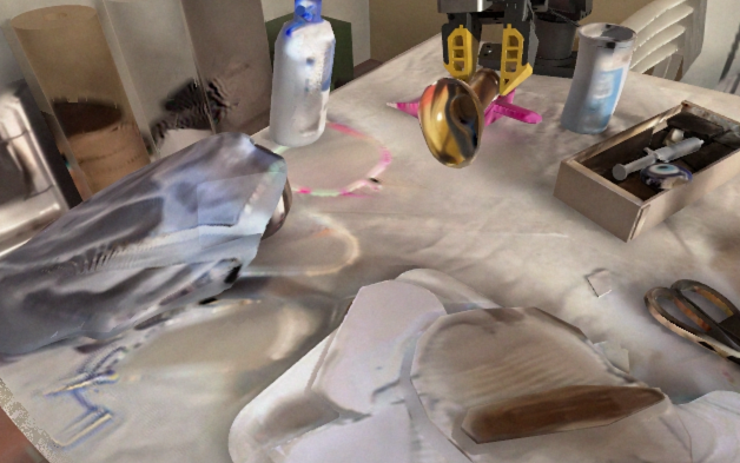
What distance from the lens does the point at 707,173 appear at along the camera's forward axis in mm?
459

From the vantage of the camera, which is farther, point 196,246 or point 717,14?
point 717,14

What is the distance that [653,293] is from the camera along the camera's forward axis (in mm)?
378

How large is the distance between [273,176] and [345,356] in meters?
0.157

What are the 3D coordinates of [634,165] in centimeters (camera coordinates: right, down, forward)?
(24.8, -6.2, 46.1)

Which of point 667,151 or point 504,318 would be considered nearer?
point 504,318

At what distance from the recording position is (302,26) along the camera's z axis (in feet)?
1.693

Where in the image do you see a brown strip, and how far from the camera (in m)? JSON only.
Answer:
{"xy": [587, 409], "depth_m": 0.297}

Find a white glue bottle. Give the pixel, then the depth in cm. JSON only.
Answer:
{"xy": [299, 77], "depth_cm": 53.0}

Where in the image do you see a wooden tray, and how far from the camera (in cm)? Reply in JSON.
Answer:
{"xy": [612, 207], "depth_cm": 43.7}

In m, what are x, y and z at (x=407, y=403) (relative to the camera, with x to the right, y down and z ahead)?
(0.023, 0.107, 0.314)

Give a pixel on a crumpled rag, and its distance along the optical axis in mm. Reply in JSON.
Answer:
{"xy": [97, 272], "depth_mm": 395}

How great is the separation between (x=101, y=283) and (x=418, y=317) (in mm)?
236

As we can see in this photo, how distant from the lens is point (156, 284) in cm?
38.5

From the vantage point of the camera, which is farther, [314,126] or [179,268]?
[314,126]

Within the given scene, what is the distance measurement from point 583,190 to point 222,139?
321 mm

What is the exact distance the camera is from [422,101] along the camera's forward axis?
0.406 meters

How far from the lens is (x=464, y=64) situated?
1.636ft

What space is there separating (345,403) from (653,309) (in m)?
0.239

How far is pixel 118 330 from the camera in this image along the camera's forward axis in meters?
0.374

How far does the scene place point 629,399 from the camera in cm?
30.0
